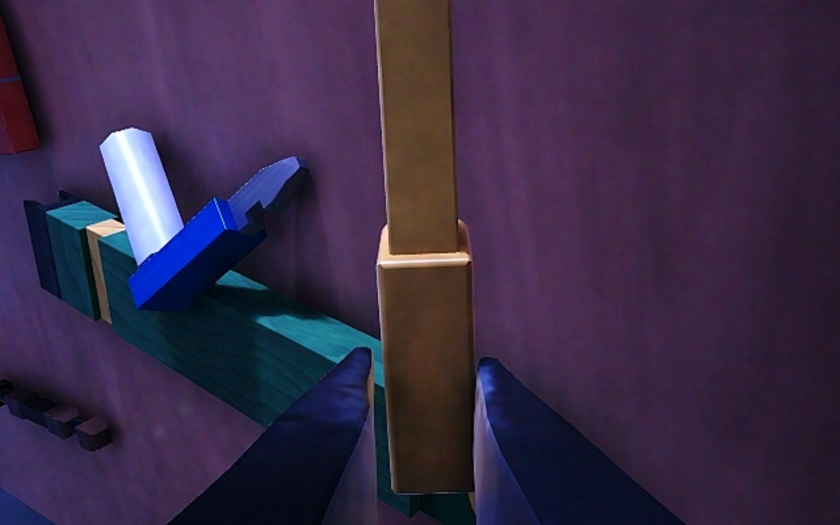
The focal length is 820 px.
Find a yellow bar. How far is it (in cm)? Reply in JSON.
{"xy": [419, 419], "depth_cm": 9.9}
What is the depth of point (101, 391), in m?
0.27
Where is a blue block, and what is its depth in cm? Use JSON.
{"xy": [194, 252], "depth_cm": 16.9}
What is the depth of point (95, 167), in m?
0.22
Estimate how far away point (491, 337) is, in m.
0.15
